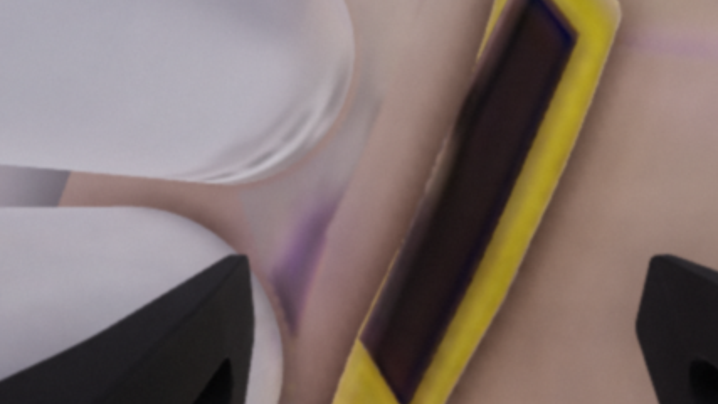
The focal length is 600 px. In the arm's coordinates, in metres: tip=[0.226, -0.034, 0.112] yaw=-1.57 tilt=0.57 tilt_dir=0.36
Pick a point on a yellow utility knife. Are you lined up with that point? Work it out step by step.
Yellow utility knife: at (404, 386)
Spot straight below the gripper: (467, 263)
Offset right in the image ≈ -0.014 m
Offset up in the image ≈ -0.026 m
Image right, in the arm's axes = (cos(yaw), sin(yaw)) = (cos(-1.57), sin(-1.57)) = (0.001, -1.000)
Image up, in the arm's axes = (-sin(yaw), cos(yaw)) = (1.000, 0.001)
Move = offset right × image right + offset up × image up = -0.014 × (0.001, -1.000) + (-0.026) × (1.000, 0.001) = (-0.026, 0.014) m
New position = tip + move = (0.226, -0.034) + (-0.026, 0.014) = (0.200, -0.020) m
Length of the move = √((-0.026)² + 0.014²) = 0.030 m
Lined up (within 0.02 m)? 0.030 ≥ 0.02, so no
